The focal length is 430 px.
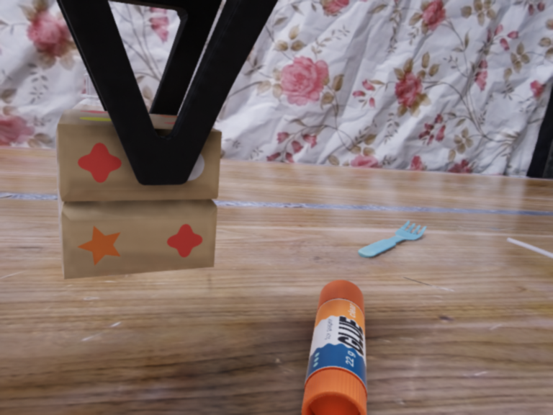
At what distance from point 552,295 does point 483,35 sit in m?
0.603

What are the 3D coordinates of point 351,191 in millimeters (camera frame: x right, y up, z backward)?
(104, 23, -600)

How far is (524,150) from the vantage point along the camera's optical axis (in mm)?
879

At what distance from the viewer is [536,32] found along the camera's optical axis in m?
0.807

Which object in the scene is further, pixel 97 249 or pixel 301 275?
pixel 301 275

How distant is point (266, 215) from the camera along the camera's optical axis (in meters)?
0.459

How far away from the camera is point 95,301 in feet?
0.858

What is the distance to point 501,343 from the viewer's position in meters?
0.260

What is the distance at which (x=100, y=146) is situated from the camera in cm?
12.4

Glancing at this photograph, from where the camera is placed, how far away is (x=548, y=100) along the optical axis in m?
0.837

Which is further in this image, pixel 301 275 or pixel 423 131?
pixel 423 131

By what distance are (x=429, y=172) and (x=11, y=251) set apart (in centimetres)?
69.1

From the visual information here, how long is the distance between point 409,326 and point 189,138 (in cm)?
20.1

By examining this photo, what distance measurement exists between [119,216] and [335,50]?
0.665 m

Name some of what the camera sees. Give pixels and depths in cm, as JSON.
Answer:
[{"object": "blue toy fork", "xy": [375, 250], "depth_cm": 37.8}, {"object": "orange glue stick", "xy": [328, 372], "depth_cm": 17.8}]

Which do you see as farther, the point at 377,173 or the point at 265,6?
the point at 377,173

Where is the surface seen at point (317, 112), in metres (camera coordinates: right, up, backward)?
(0.071, 0.166, -0.749)

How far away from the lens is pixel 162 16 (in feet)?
2.131
